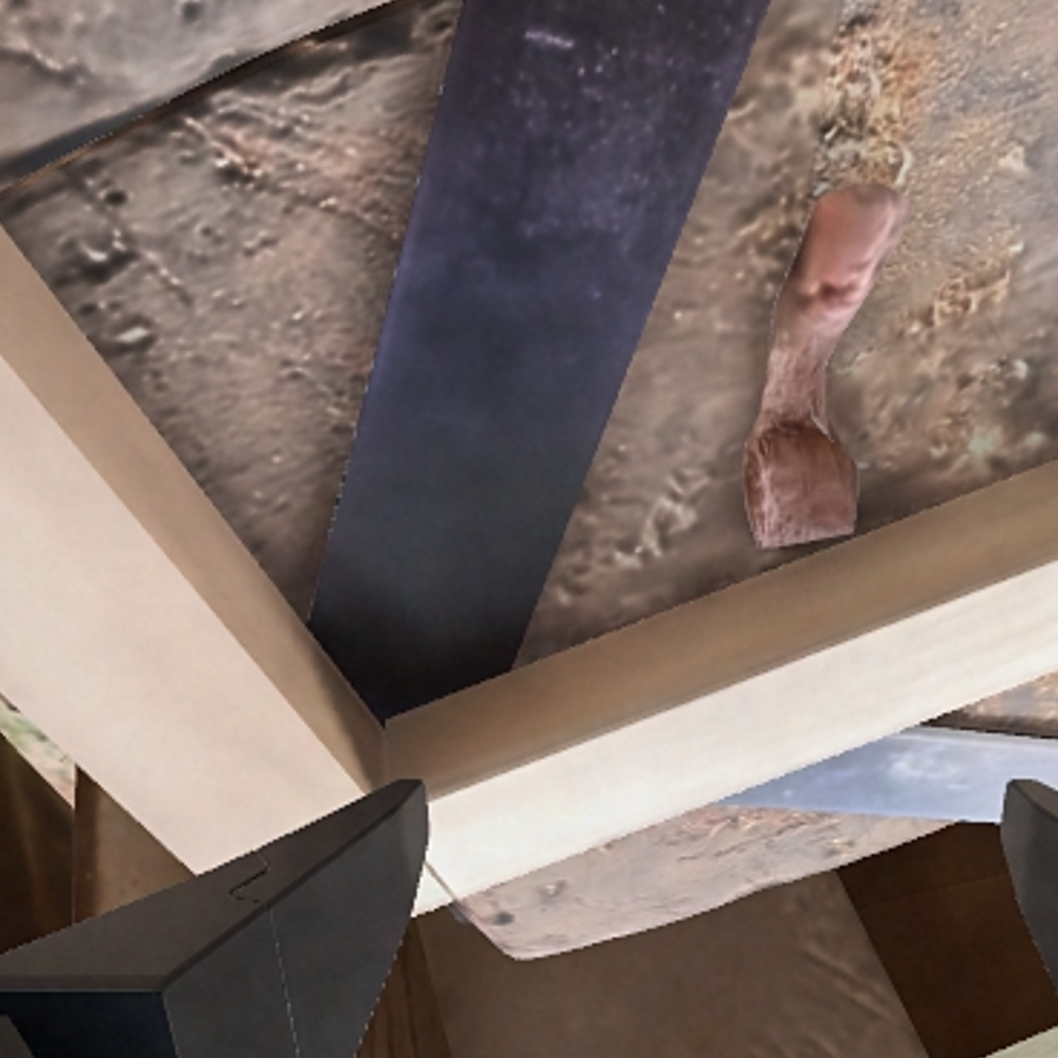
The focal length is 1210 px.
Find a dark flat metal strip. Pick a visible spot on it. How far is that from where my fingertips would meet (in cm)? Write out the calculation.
Where the fingertips would meet: at (715, 799), depth ≈ 18.3 cm
Dark flat metal strip: at (432, 608), depth ≈ 28.5 cm
Ahead = object depth - fingertip depth = 28.5 - 18.3 = 10.2 cm
Right of the fingertips ≈ -6.5 cm
Down from the fingertips ≈ -2.7 cm
Distance = sqrt(ahead^2 + right^2 + down^2) = sqrt(10.2^2 + (-6.5)^2 + (-2.7)^2) = 12.4 cm
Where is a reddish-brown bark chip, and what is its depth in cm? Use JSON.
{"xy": [861, 237], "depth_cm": 23.0}
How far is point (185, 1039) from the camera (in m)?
0.112
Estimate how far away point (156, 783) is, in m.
0.258
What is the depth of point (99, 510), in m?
0.213
